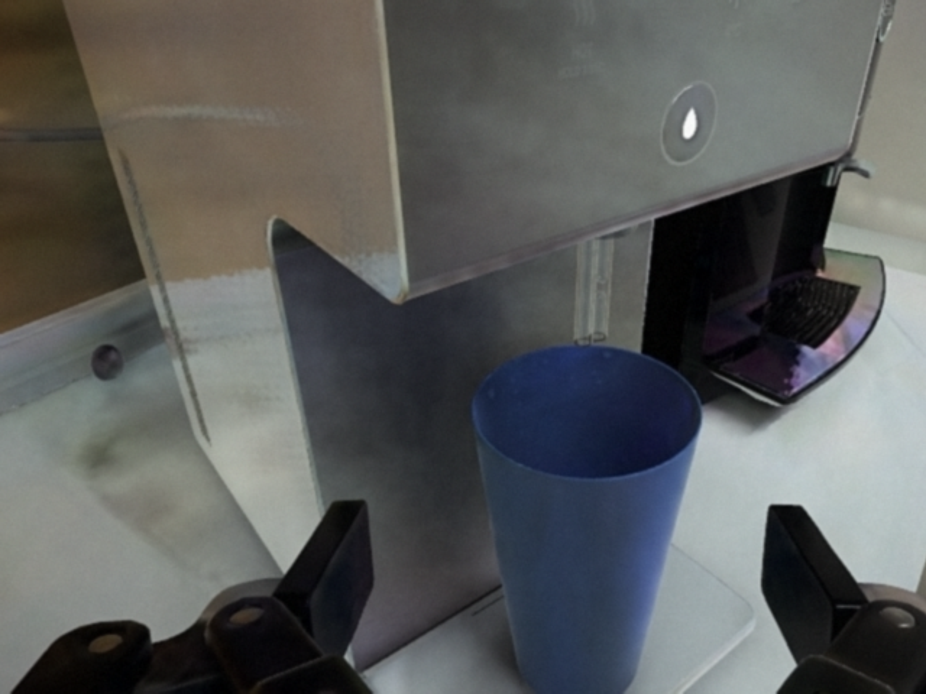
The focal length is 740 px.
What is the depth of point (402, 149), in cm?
14.9
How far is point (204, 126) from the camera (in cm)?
24.2
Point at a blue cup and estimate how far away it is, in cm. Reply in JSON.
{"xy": [608, 422], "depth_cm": 33.2}
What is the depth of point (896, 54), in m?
1.094
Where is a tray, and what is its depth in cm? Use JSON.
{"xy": [415, 644], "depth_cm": 35.9}
